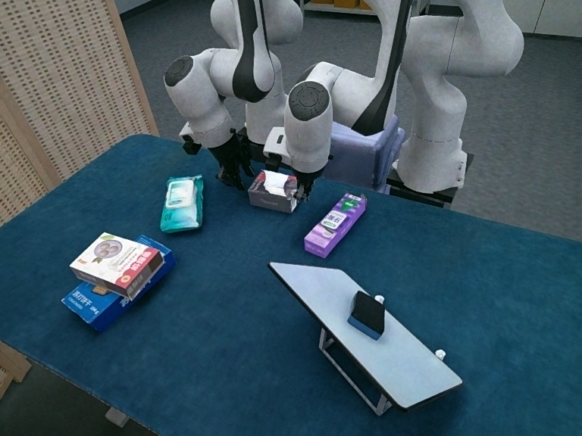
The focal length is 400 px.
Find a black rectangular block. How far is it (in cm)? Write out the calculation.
Position in the image: (368, 315)
Endpoints: (351, 304), (384, 325)
Span in pixels = √((384 − 351)² + (325 − 304)²) = 39 px
Actual span ≈ 6.4 cm
Distance = focal length × actual span ÷ span in pixels = 400 × 6.4 ÷ 39 = 65.6 cm
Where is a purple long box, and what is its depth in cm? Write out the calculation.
Position in the image: (347, 210)
Endpoints: (326, 215), (346, 233)
Span in pixels = √((346 − 326)² + (233 − 215)²) = 27 px
Actual span ≈ 6.2 cm
Distance = focal length × actual span ÷ span in pixels = 400 × 6.2 ÷ 27 = 91.9 cm
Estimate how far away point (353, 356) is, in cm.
52.8
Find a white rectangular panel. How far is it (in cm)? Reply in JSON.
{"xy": [389, 372], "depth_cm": 54.3}
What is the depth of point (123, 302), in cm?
81.1
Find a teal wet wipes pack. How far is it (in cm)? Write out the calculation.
Position in the image: (186, 202)
Endpoints: (164, 203), (202, 203)
Span in pixels = 202 − 164 = 38 px
Actual span ≈ 9.4 cm
Distance = focal length × actual span ÷ span in pixels = 400 × 9.4 ÷ 38 = 98.9 cm
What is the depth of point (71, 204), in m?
1.087
